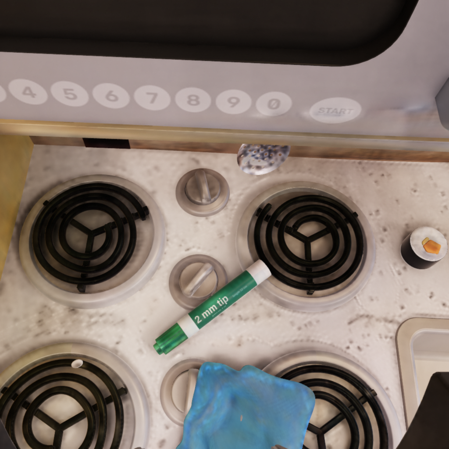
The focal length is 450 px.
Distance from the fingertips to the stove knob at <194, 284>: 25cm.
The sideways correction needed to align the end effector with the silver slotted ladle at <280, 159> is 7cm to the right.
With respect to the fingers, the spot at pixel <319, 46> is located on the right.
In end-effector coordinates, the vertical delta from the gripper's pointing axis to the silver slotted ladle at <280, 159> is 2cm up.
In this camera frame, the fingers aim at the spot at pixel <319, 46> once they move up.
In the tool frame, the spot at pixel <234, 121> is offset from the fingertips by 1cm to the right, 9cm up and 9cm forward.
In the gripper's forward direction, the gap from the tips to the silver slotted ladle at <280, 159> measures 29cm.
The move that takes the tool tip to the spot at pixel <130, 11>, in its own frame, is 2cm to the left, 13cm up and 6cm forward.
